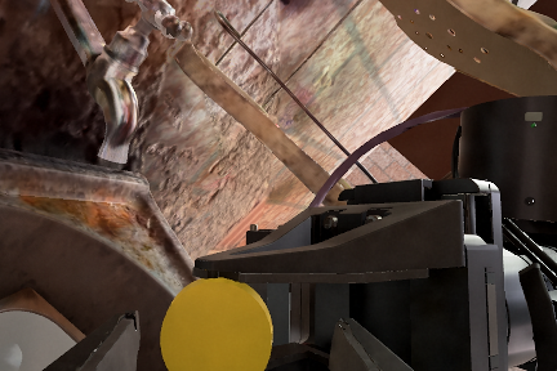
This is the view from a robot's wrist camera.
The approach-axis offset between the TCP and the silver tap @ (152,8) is 0.167 m.
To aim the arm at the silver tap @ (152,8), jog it 0.051 m left and 0.074 m up.
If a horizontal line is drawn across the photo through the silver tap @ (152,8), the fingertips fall below it.
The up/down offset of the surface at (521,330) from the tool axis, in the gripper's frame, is 0.036 m down.
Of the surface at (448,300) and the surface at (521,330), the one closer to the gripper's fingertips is the surface at (448,300).
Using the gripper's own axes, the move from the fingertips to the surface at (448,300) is 0.069 m right, 0.012 m down and 0.029 m forward.
